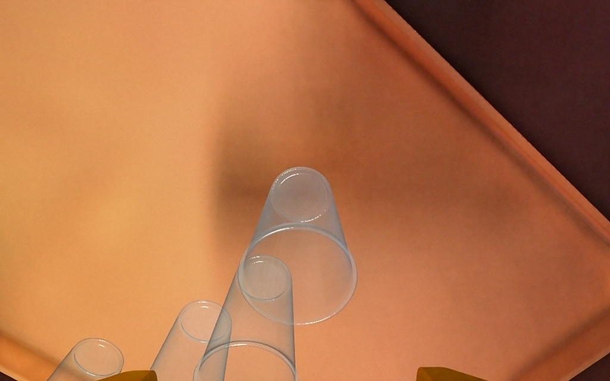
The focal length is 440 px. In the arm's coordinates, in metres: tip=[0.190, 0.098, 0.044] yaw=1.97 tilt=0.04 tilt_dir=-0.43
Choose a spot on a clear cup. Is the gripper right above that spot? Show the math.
Clear cup: pixel (291, 279)
Going straight down, the gripper lands at: (295, 214)
Error right in the picture ~ 0.000 m
Error up in the picture ~ -0.006 m
Picture right, in the arm's axes = (cos(yaw), sin(yaw)) = (cos(1.97), sin(1.97)) = (-0.389, 0.921)
Picture up, in the arm's axes = (-sin(yaw), cos(yaw)) = (-0.921, -0.389)
Move = error right * picture right + error up * picture up = 0.000 * (-0.389, 0.921) + (-0.006) * (-0.921, -0.389) = (0.006, 0.002) m
New position = tip + move = (0.190, 0.098) + (0.006, 0.002) = (0.196, 0.100) m
Distance to move = sqrt(0.006**2 + 0.002**2) = 0.006 m
Lined up (within 0.02 m)? 0.006 < 0.02, so yes
